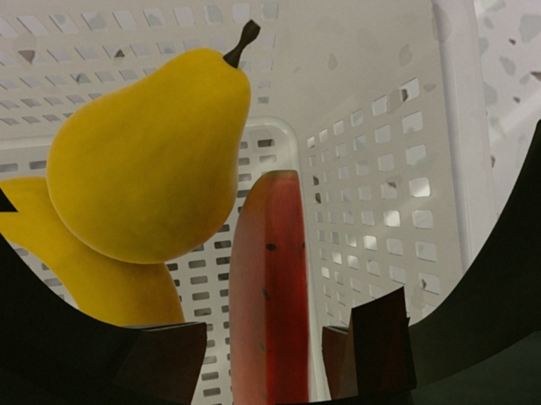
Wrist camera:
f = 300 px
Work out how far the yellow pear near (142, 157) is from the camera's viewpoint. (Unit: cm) 9.5 cm
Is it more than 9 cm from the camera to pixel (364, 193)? yes
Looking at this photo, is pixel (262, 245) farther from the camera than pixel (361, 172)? no
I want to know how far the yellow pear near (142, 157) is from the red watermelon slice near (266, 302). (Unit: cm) 6.9 cm
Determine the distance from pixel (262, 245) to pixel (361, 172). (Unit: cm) 10.1 cm
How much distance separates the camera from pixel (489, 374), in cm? 1.4 cm
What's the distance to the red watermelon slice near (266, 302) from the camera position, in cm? 11.4 cm
